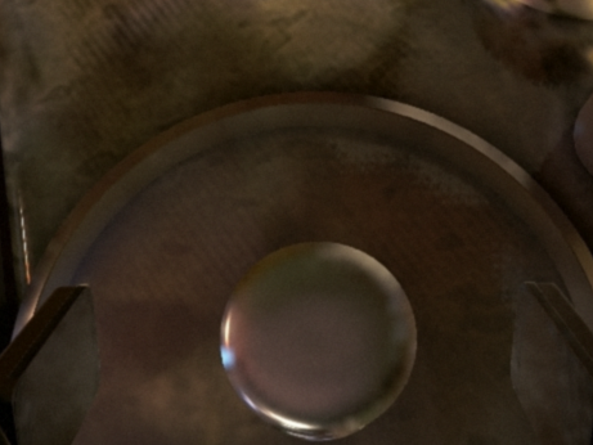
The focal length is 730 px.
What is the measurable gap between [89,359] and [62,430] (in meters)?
0.02

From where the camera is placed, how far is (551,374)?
0.12m

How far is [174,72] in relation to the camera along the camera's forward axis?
0.26 meters

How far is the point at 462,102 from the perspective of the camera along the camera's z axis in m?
0.26

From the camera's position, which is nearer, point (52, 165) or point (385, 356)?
point (385, 356)

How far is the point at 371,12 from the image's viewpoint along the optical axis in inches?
10.59

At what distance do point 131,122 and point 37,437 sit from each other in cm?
16.3

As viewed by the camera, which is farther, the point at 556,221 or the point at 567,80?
the point at 567,80

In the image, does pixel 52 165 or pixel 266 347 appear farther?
pixel 52 165

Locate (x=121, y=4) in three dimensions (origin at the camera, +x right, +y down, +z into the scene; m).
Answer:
(-0.065, -0.081, 0.272)

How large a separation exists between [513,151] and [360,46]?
66 millimetres

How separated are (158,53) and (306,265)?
0.13m

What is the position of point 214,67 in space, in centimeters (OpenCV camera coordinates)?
(-3.0, -5.6, 26.2)

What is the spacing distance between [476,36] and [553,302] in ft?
0.55

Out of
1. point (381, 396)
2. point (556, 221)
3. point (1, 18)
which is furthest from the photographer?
point (1, 18)

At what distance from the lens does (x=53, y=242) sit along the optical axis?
0.23 metres

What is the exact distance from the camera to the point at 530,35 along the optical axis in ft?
0.87

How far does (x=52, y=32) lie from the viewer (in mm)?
269

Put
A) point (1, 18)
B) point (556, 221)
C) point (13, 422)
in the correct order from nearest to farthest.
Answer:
1. point (13, 422)
2. point (556, 221)
3. point (1, 18)

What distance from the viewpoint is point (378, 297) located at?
16.9 cm

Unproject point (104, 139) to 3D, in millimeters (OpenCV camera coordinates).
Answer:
(-66, -29, 254)

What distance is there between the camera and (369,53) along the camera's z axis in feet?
0.86

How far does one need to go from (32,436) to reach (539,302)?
83mm
